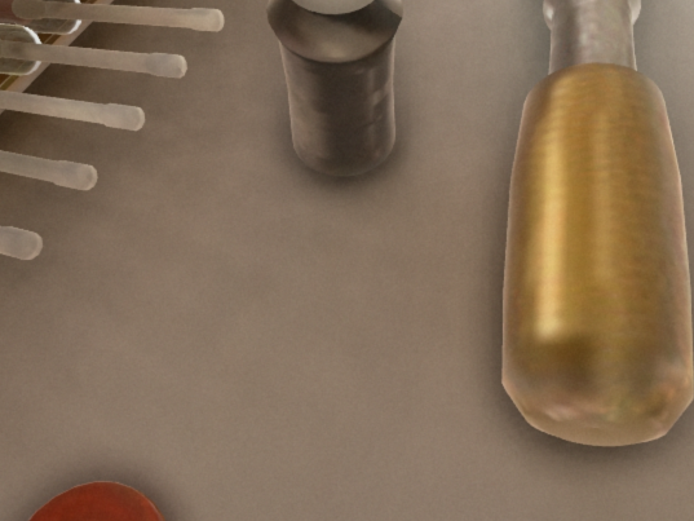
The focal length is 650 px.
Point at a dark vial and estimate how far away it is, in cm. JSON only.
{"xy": [340, 123], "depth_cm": 11.8}
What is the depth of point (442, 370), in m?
0.110
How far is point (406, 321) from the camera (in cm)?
11.5
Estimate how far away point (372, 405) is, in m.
0.107
